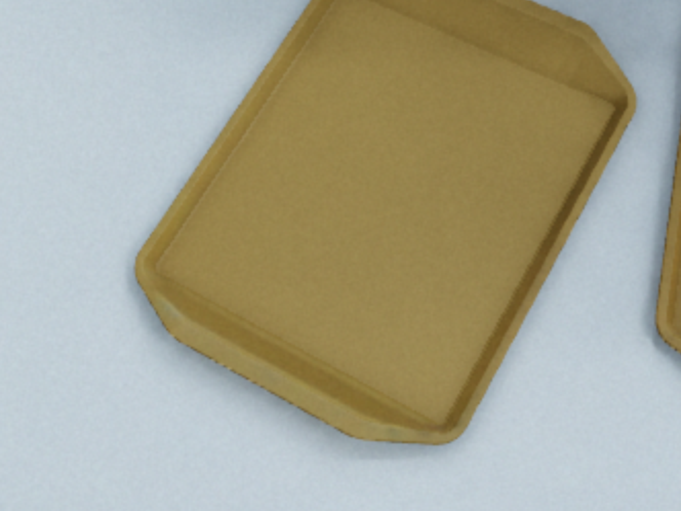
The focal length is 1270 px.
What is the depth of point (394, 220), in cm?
111.0
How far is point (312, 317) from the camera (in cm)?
107.4
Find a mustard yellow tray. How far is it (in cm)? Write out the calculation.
Pixel: (427, 148)
Edge pixels: (238, 106), (549, 274)
Span in the image = sqrt((549 - 238)^2 + (274 - 106)^2) = 353 px
Physical span ≈ 31.2 cm
Depth = focal length * physical span / span in the image = 1270 * 31.2 / 353 = 112.2 cm
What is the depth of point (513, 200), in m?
1.109
